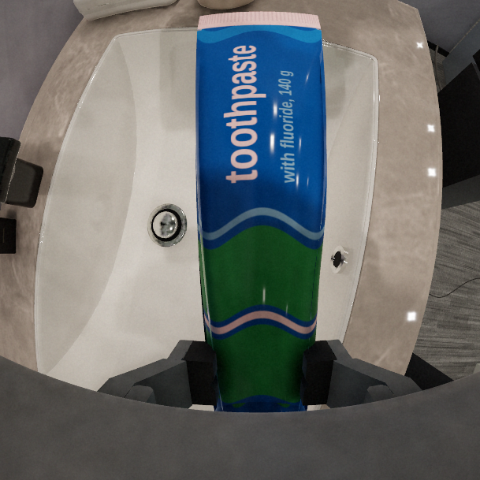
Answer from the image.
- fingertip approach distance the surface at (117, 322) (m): 0.202
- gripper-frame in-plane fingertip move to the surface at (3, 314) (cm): left: 32.8 / down: 5.6
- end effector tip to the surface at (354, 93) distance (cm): 28.8
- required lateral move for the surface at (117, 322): left
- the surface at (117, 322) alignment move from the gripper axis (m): left: 0.192 / down: 0.081
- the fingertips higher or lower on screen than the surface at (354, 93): lower
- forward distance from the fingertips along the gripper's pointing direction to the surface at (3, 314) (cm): 10.5
